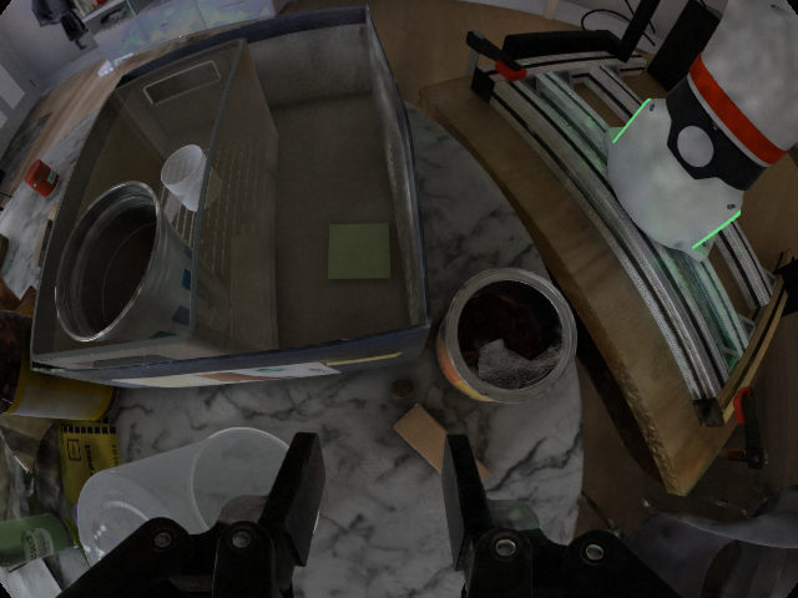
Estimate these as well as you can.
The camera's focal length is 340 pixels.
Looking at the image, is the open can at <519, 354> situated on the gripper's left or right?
Right, that's it.
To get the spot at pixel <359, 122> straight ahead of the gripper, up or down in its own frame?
To aim directly at the spot at pixel <359, 122>, the end effector must shift, in its own frame, up.
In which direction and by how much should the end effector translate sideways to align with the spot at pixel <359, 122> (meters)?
I'd say 0.036 meters left.
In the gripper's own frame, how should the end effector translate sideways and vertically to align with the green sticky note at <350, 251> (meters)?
To center the green sticky note at <350, 251> on the tool axis, the gripper moves 0.033 meters left and 0.037 meters up.
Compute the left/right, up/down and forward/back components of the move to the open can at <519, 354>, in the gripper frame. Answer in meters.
Move the gripper 0.093 meters right, 0.029 meters down and 0.130 meters forward.
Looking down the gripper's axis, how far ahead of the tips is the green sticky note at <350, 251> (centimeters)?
Roughly 19.0 centimeters.
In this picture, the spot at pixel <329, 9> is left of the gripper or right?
Left for the spot at pixel <329, 9>.
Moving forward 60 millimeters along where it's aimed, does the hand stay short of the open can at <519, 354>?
yes
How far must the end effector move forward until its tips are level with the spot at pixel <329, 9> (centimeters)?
21.1 centimeters more.
